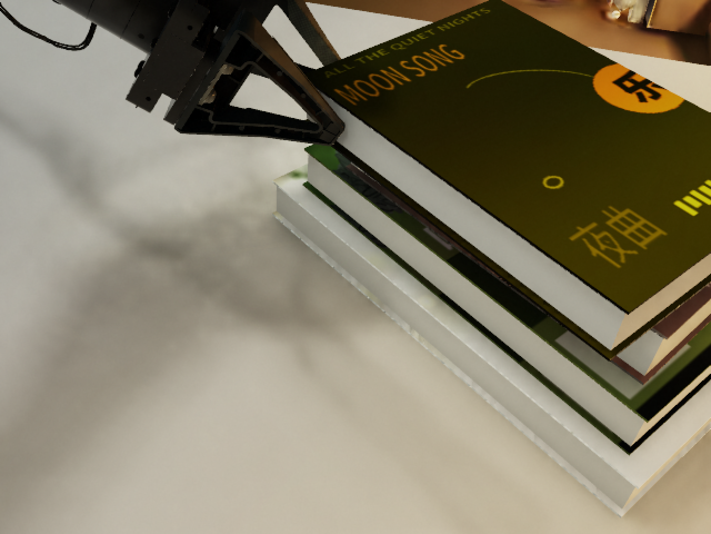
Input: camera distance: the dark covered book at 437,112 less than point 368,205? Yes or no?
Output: Yes
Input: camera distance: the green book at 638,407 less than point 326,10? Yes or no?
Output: Yes
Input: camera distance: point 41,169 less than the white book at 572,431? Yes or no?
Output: No
